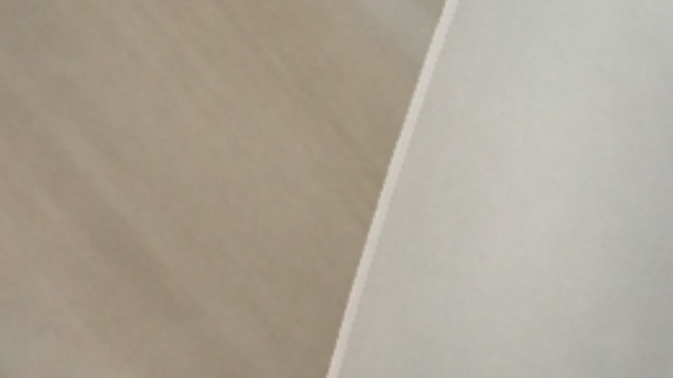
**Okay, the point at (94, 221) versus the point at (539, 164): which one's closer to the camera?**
It's the point at (539, 164).

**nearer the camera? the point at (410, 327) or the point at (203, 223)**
The point at (410, 327) is in front.

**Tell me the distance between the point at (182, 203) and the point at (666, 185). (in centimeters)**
Estimated: 70 centimeters.

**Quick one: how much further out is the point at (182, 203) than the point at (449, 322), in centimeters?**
Roughly 67 centimeters farther from the camera.

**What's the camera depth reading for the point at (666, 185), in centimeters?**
Its depth is about 16 centimeters.

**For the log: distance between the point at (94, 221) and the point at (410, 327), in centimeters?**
That's roughly 65 centimeters.

